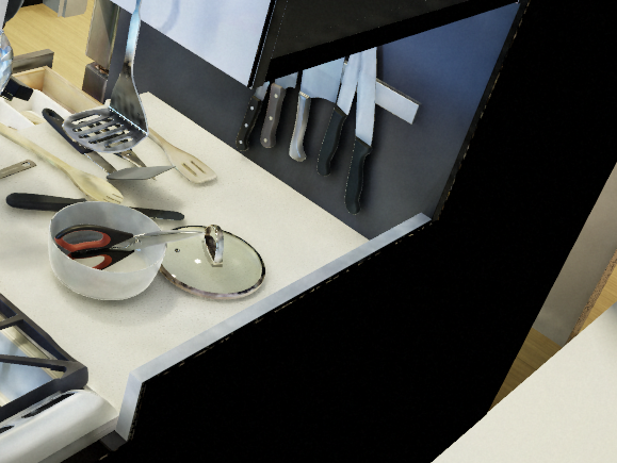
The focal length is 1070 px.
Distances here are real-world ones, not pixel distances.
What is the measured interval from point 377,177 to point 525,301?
0.94 meters

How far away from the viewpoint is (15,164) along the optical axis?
5.775ft

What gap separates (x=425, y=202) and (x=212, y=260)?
14.87 inches

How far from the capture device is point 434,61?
66.64 inches

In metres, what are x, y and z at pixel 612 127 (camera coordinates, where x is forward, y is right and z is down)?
(2.356, 0.652, -0.225)

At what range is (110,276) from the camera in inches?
58.90

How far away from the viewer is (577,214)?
8.359 ft

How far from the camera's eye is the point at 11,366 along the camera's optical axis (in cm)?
138.9

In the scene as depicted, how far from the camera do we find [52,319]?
1481 millimetres

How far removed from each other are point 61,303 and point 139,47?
0.73 meters

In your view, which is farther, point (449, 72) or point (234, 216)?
point (234, 216)

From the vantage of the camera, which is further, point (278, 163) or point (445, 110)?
point (278, 163)

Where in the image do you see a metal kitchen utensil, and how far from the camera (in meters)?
[127,102], 1.156 meters

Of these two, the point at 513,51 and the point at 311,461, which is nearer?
the point at 513,51

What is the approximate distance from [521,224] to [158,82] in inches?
31.10

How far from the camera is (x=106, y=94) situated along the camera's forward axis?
2.17 metres

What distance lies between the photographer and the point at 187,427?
1.45 meters

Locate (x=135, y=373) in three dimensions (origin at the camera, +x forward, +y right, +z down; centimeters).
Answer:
(129.4, -21.0, 17.3)
